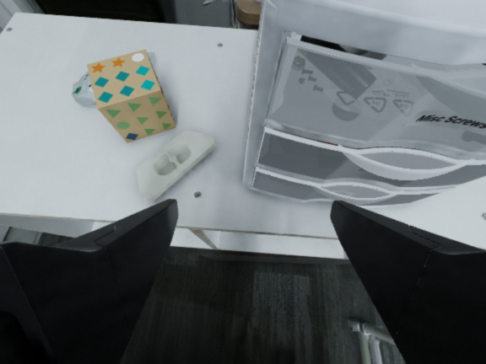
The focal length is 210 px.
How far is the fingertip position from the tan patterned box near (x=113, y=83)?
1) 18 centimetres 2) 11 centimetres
1)
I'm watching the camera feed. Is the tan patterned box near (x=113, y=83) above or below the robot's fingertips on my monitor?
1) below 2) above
2)
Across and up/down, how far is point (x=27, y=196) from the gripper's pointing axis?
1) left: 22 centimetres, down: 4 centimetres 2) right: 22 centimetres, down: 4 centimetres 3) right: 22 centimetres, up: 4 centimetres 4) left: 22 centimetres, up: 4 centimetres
1)
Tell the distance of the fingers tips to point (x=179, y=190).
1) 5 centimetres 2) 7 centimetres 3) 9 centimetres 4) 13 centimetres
4)
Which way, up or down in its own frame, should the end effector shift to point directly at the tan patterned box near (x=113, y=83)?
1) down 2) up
2)
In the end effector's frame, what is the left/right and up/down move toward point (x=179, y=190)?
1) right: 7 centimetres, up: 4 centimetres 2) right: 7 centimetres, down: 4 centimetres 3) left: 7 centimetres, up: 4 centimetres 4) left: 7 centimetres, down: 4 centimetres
4)
